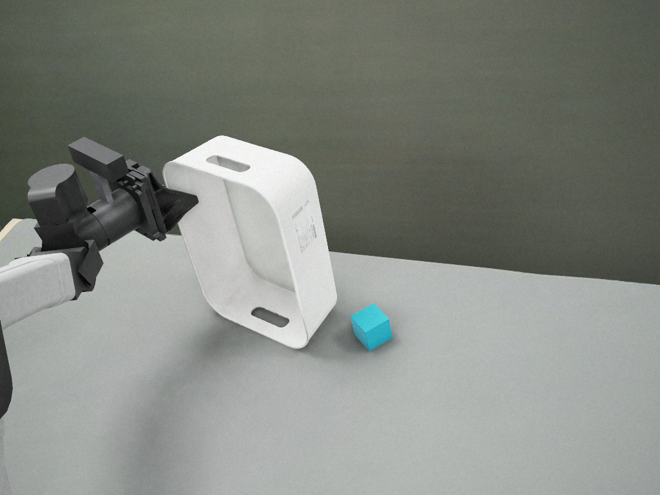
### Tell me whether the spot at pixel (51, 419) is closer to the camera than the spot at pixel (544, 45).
Yes.

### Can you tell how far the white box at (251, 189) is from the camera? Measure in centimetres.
Somewhere near 110.4 centimetres.

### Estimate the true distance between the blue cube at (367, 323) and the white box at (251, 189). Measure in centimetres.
Around 25.2 centimetres.

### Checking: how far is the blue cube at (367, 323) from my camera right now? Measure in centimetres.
That's 106.6 centimetres.

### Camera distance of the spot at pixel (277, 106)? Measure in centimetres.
Roughly 191.1 centimetres from the viewpoint.

